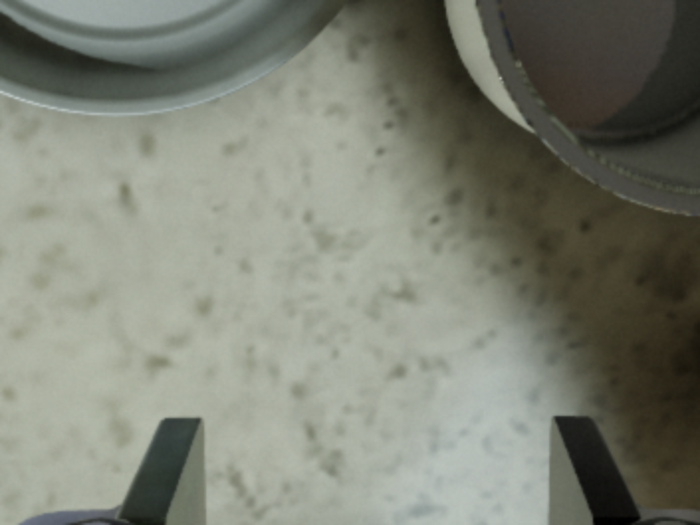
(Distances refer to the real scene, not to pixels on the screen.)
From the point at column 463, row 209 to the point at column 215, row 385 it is 8 cm.
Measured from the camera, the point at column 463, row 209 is 34 cm away.
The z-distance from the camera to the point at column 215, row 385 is 34 cm.
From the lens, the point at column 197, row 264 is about 34 cm away.
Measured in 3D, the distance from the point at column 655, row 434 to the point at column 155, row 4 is 18 cm.
